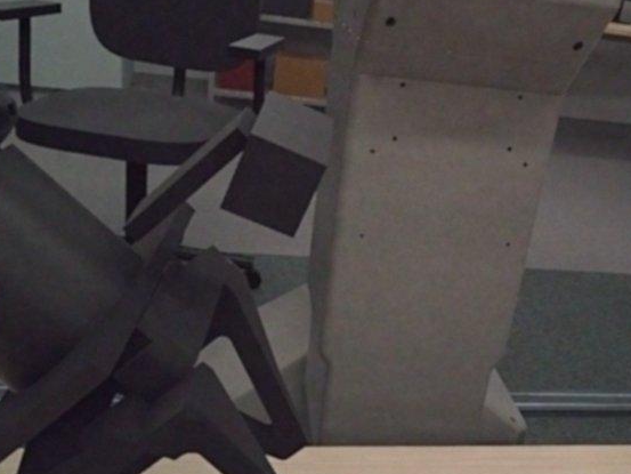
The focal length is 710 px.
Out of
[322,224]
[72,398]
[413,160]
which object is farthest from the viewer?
[322,224]

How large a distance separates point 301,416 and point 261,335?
2.145 ft

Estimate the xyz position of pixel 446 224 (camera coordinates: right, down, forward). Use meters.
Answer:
(0.116, -0.011, 0.621)

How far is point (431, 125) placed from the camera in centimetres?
58.5

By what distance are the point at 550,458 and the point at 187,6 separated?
168.1 cm

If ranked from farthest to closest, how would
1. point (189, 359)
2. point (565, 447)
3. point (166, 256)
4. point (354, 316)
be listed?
1. point (354, 316)
2. point (565, 447)
3. point (166, 256)
4. point (189, 359)

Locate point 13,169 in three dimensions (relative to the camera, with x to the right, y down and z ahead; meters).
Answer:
(-0.088, -0.020, 0.219)

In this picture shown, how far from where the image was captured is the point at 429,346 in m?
0.67

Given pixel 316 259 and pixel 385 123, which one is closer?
pixel 385 123

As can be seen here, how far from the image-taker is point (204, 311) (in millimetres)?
244

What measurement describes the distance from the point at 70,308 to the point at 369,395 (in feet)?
1.65

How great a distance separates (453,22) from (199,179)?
36.2 centimetres

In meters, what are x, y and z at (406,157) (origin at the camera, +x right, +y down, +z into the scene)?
(0.077, -0.067, 0.594)

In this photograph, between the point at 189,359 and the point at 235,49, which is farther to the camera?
the point at 235,49

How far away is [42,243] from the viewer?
0.21 m

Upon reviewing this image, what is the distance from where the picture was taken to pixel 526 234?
633 millimetres

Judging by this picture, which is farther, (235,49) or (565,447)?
(235,49)

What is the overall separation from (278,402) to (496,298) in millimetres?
416

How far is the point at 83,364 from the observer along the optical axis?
0.19 meters

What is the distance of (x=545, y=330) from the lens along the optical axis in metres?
1.98

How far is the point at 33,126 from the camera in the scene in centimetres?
163.9

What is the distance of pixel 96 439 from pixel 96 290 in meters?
0.04

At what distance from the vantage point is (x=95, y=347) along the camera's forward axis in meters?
0.20
